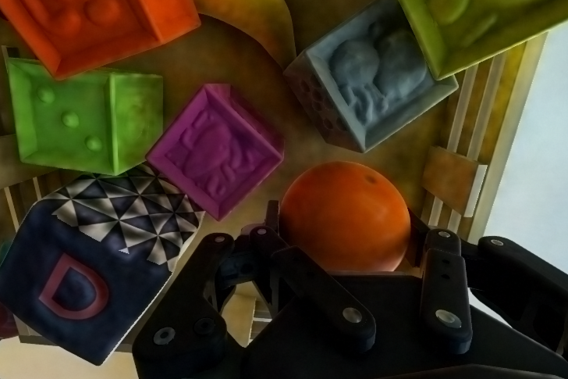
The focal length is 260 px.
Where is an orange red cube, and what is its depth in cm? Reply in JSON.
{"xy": [102, 0], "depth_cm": 9.4}
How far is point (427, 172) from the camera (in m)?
0.184
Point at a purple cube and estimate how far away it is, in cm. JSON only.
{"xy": [214, 130], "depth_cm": 13.5}
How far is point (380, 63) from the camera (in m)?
0.118
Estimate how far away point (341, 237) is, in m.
0.117
